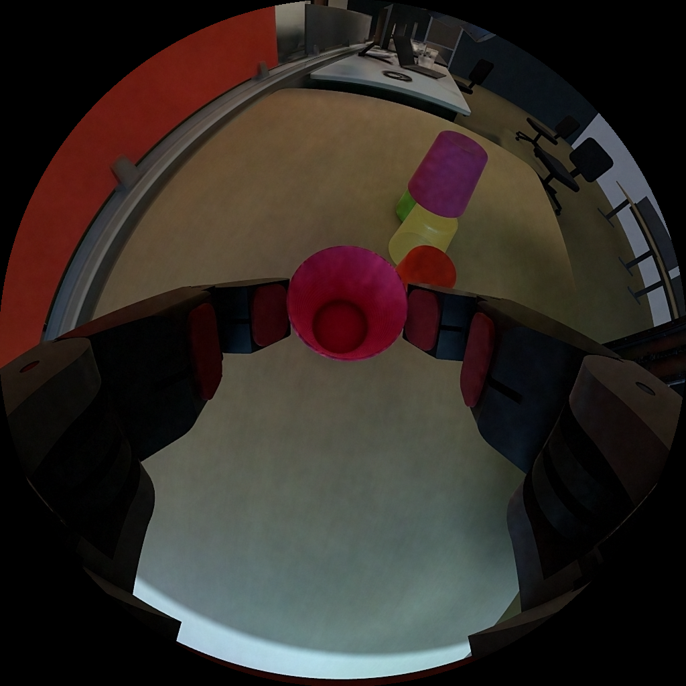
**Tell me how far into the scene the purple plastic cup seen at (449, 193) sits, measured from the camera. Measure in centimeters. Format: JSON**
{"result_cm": 19.2}

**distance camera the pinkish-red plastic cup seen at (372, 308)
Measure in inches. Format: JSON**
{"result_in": 8.0}

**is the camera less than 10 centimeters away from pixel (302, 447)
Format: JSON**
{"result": false}

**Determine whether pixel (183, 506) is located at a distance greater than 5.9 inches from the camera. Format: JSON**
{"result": true}

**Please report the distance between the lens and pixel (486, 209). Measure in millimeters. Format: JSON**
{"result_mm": 350}

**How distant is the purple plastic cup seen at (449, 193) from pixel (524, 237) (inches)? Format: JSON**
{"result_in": 12.1}

